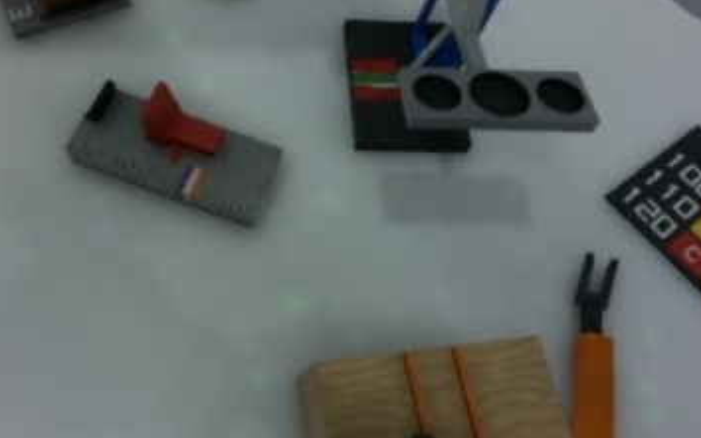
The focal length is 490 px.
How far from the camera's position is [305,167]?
302 millimetres

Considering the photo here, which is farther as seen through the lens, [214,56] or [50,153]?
[214,56]

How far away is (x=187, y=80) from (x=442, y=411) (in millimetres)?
241

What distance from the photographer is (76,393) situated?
0.216 m

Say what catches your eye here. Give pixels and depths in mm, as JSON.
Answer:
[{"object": "fork", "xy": [600, 431], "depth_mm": 262}, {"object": "chart", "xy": [690, 201], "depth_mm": 349}, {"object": "balance", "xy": [393, 96], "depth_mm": 328}]

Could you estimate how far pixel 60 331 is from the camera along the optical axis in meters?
0.225

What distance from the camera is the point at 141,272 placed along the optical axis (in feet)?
0.818

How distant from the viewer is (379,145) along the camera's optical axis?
312mm

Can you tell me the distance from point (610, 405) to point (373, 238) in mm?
142

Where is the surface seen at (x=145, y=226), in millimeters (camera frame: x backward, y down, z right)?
(-261, 4, -115)

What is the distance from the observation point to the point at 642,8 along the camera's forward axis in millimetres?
423

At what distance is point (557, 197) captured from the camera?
334mm

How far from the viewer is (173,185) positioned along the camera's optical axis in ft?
0.852

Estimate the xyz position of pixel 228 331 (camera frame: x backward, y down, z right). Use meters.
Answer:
(-0.248, 0.060, -0.064)

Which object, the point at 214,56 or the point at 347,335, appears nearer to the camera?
the point at 347,335

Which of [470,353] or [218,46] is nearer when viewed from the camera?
[470,353]

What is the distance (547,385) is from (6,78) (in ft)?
1.107

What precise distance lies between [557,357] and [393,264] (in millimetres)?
99
